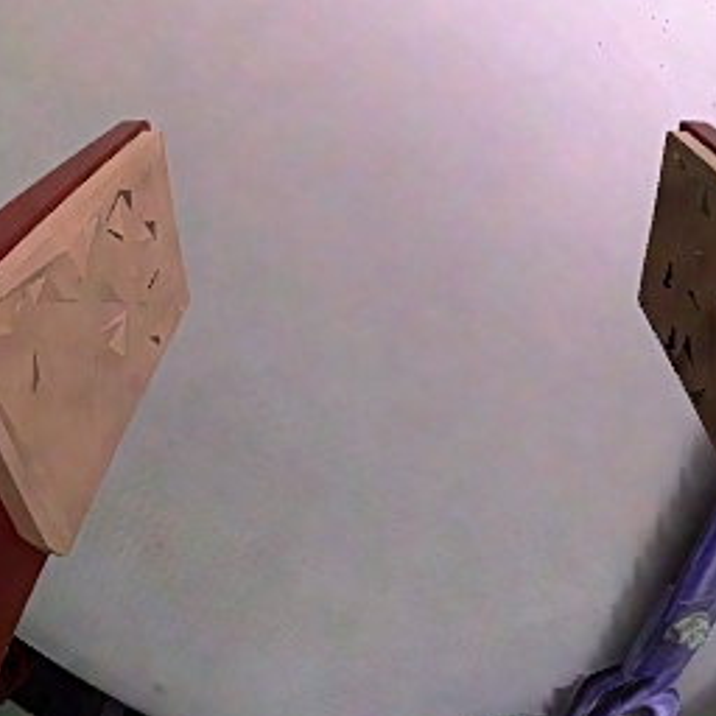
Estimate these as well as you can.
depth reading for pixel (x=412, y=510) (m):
0.173
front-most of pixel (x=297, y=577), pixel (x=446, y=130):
pixel (x=446, y=130)
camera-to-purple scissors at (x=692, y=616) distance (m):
0.176
